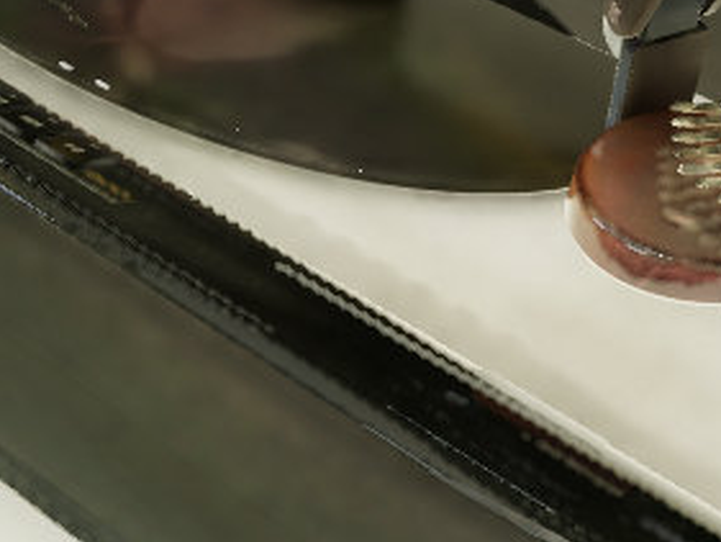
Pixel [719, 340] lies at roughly 0.279 meters from the camera.
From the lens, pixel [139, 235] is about 0.189 meters away.
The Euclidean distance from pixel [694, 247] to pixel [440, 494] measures 0.083 meters.
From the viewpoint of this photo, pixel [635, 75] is 0.211 meters away.
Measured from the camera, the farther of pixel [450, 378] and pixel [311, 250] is pixel [311, 250].
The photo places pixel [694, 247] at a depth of 0.194 meters.
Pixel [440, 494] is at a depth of 0.158 meters.
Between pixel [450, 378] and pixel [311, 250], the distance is 0.129 meters.
